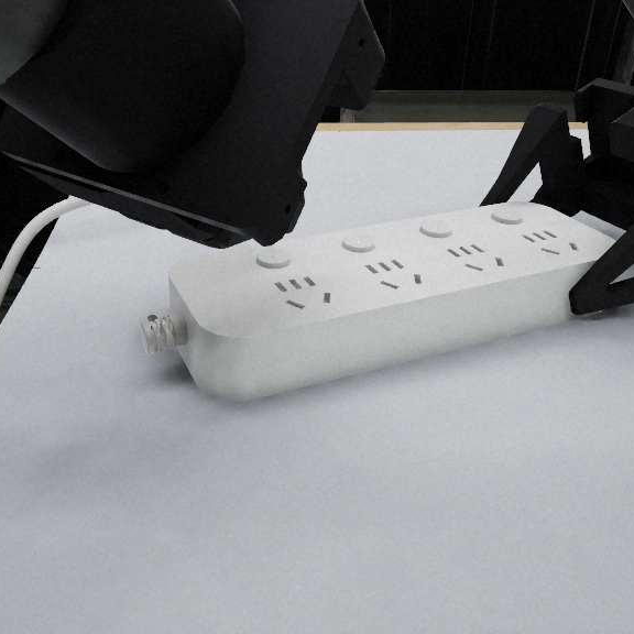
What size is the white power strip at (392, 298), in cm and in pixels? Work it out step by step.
Physical span ≈ 19.4 cm
Edge pixels: (143, 341), (593, 264)
Apparent span = √((593 − 143)² + (341 − 264)²) = 457 px
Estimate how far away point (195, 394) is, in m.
0.244
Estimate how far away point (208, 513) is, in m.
0.195
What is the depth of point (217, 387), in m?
0.240
